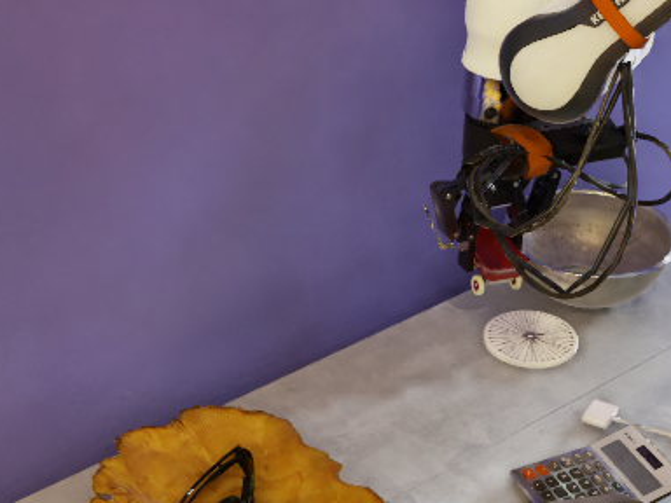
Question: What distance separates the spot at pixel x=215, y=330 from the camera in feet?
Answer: roughly 5.7 feet

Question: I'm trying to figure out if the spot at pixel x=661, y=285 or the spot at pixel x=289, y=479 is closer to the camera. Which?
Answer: the spot at pixel x=289, y=479

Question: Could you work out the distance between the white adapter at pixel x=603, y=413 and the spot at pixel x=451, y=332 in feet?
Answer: roughly 0.7 feet

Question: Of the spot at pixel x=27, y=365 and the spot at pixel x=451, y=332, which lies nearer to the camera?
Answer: the spot at pixel x=27, y=365

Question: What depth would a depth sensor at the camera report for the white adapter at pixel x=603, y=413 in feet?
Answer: roughly 5.7 feet

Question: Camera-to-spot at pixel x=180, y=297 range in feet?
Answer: roughly 5.5 feet

